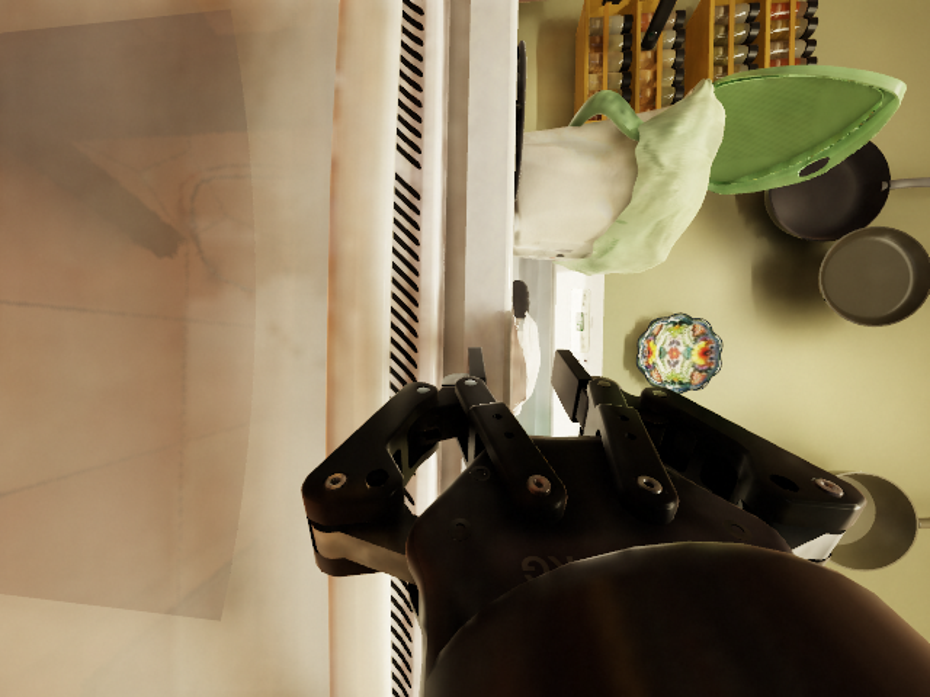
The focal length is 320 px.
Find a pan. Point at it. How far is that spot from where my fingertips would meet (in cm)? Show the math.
Where the fingertips would meet: at (517, 362), depth ≈ 17.2 cm
Pan: at (882, 295), depth ≈ 74.2 cm
Forward = object depth − fingertip depth = 74.2 − 17.2 = 57.0 cm
Right of the fingertips ≈ 94.4 cm
Down from the fingertips ≈ -13.1 cm
Distance = √(forward² + right² + down²) = √(57.0² + 94.4² + (-13.1)²) = 111.0 cm
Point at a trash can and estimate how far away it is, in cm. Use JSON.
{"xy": [643, 182], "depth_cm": 35.2}
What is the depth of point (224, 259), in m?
0.236
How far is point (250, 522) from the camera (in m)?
0.235
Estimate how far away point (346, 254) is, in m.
0.165
